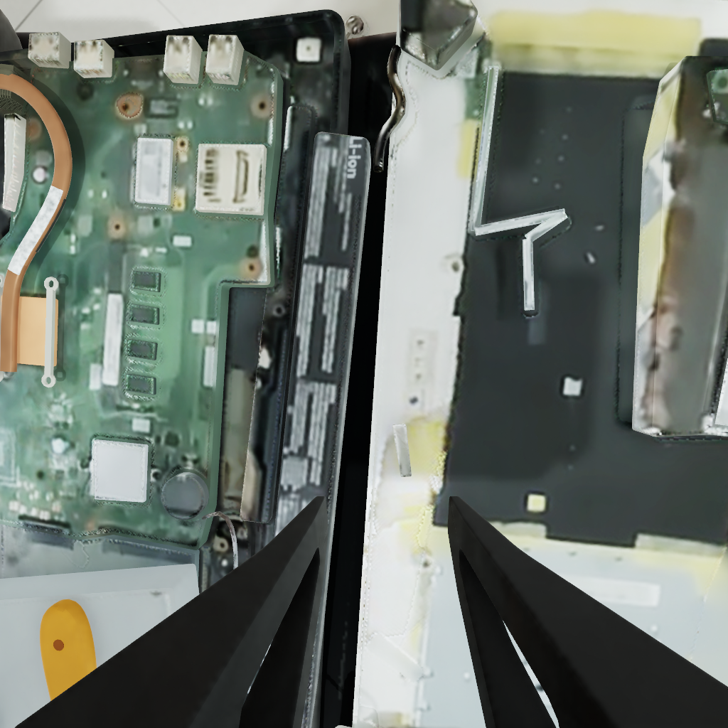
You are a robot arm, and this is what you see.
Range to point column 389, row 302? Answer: 139 millimetres
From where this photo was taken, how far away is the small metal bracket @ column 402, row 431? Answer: 136 millimetres
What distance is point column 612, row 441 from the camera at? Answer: 137 millimetres
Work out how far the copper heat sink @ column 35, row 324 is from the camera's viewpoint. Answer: 143 millimetres
